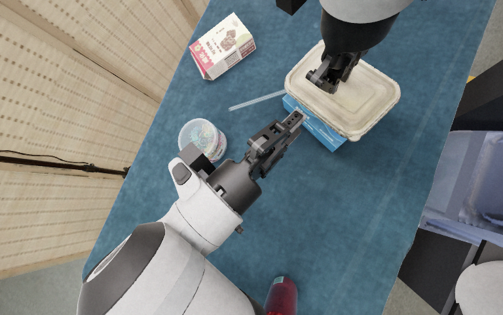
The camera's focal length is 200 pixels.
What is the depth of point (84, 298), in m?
0.145
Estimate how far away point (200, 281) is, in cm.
17.2
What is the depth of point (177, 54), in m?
1.127
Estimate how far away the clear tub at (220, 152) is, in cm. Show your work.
Actual size ≈ 7.7 cm
Edges: (214, 161), (222, 132)
Apparent size = √((222 - 214)² + (161 - 132)²) = 30 px
Distance from the camera = focal length × actual size / apparent size = 200 × 7.7 / 30 = 51.3 cm
